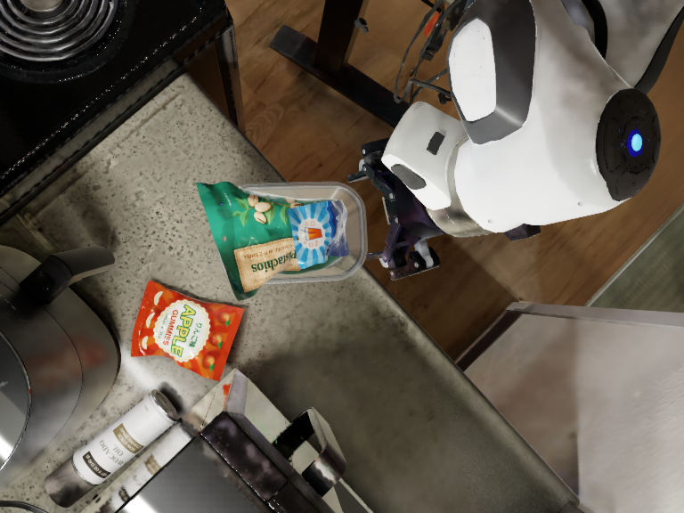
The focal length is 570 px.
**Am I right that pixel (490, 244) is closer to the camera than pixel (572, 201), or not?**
nope

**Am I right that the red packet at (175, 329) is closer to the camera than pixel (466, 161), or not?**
nope

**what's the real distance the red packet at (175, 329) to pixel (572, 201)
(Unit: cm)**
roughly 55.0cm

